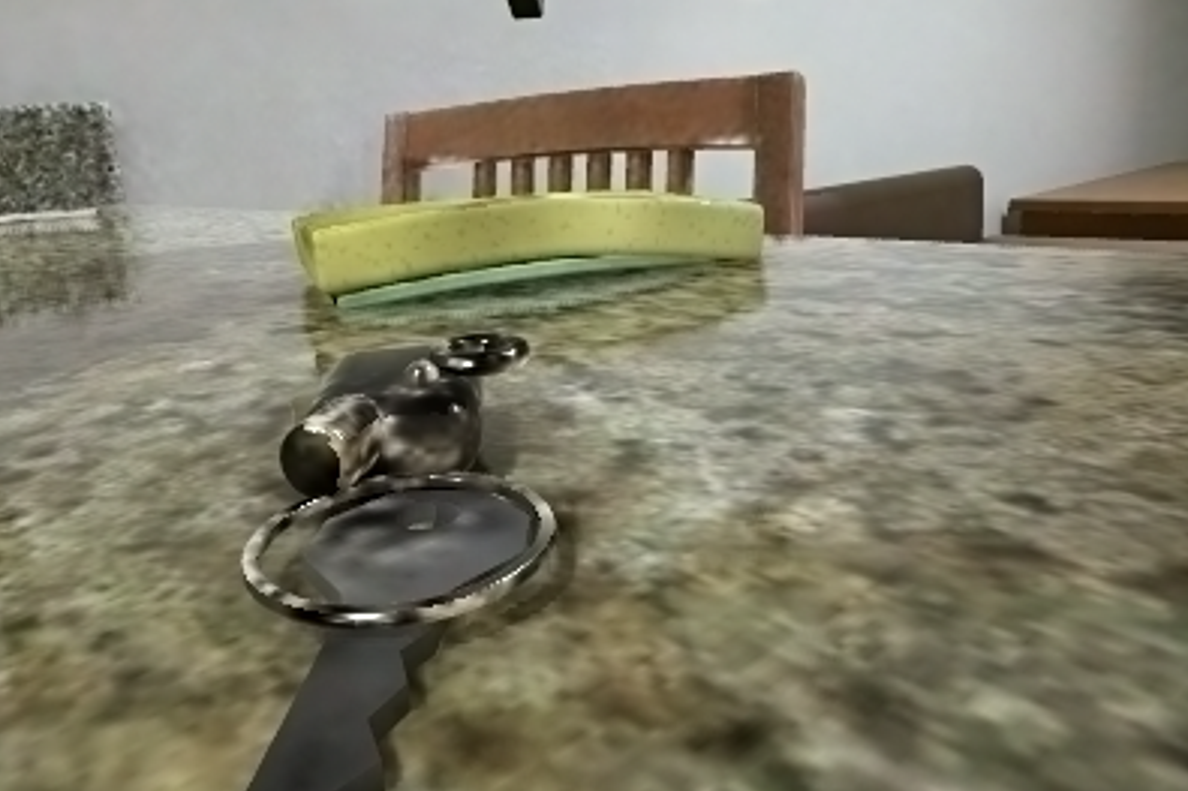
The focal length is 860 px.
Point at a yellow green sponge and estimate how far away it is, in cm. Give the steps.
Location: (479, 251)
Endpoints: (304, 265), (763, 207)
Span in the image = √((763 − 304)² + (265 − 207)²) = 463 px
True span ≈ 11.3 cm
Distance = focal length × true span / span in the image = 860 × 11.3 / 463 = 21.0 cm
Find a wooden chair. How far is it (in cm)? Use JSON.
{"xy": [771, 109], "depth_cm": 73.4}
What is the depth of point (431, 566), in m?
0.07
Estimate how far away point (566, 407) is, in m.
0.11
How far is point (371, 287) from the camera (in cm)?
19.6
